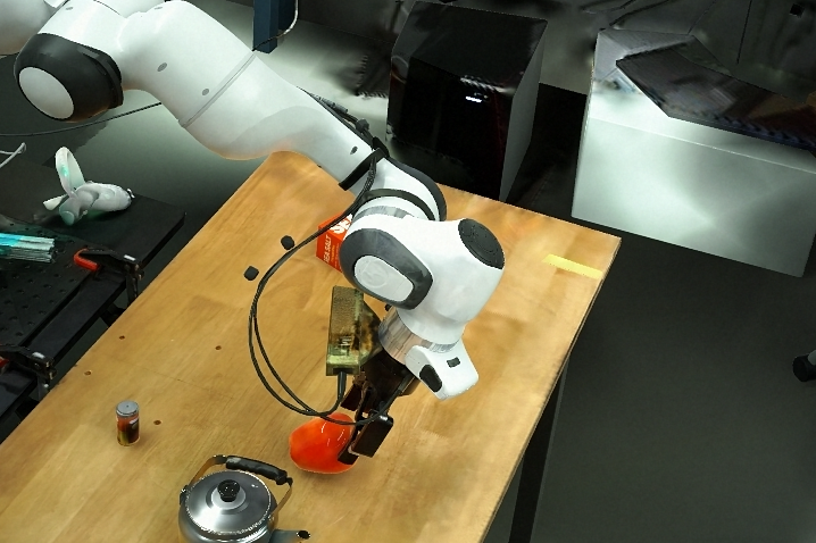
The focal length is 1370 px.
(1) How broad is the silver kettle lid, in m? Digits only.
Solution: 0.10
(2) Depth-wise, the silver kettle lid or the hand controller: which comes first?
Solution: silver kettle lid
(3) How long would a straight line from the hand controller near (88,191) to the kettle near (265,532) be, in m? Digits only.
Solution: 0.72
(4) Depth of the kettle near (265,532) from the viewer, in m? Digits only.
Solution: 1.56
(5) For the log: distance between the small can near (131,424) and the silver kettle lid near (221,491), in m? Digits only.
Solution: 0.21
